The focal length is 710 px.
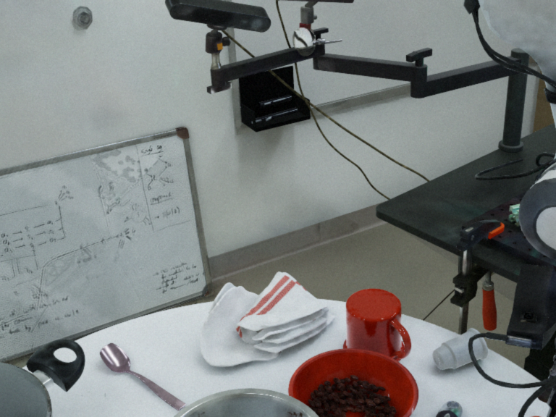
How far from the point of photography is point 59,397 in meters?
0.995

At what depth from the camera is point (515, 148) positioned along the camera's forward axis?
138.0 centimetres

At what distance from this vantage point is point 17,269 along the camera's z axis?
2148 mm

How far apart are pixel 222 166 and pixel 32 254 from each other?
0.667m

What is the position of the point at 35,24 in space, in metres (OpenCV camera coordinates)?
(-0.658, -0.499, 1.941)

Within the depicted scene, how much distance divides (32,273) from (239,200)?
2.388ft

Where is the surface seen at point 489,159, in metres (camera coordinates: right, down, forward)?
(0.405, -0.094, 1.362)

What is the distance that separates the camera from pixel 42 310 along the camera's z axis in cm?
221.7

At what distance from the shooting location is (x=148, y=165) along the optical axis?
225.2cm

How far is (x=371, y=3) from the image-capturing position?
2.443m

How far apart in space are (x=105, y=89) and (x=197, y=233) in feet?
1.880

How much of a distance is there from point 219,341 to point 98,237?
50.15 inches

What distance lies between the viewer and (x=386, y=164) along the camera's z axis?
2.771 m

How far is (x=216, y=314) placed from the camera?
3.455 ft

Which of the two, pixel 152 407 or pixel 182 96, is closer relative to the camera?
pixel 152 407

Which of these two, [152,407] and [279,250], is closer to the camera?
[152,407]

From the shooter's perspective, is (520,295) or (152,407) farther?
(152,407)
